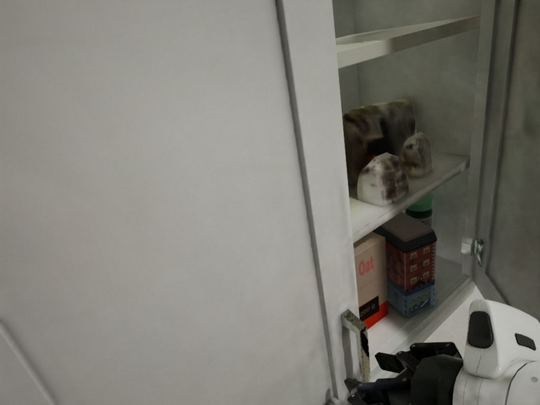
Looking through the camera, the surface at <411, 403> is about 333 mm away.
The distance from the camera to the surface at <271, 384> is 412 mm.
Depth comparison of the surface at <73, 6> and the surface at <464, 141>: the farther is the surface at <464, 141>.
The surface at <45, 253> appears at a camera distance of 234 mm.
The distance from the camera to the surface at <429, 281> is 644 mm.
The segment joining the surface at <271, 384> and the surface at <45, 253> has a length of 296 mm.
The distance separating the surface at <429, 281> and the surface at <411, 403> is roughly 352 mm.
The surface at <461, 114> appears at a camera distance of 638 mm.
